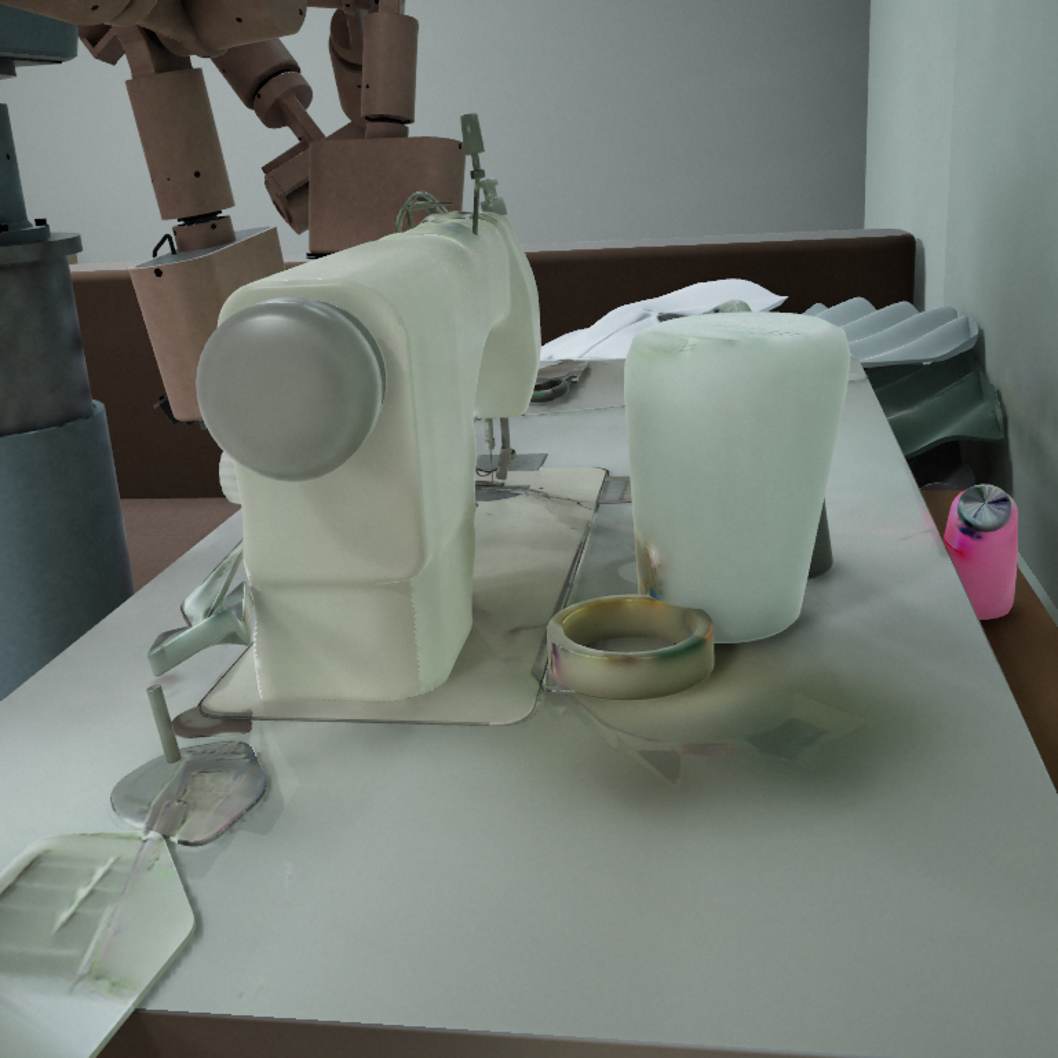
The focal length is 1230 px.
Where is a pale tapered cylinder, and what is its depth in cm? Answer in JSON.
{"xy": [715, 404], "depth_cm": 62.6}
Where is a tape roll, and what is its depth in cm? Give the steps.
Pixel: (696, 646)
Opposite edges: (548, 647), (713, 647)
Apparent size = 713 - 548 = 165 px
Physical size ≈ 8.8 cm
Distance from the camera = focal length × physical size / apparent size = 1230 × 8.8 / 165 = 65.6 cm
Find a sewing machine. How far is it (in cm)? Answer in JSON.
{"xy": [318, 474], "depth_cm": 54.8}
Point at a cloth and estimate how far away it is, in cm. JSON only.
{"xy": [937, 331], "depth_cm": 176.0}
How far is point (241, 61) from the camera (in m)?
1.291
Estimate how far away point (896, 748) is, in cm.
57.4
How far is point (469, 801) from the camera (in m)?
0.552
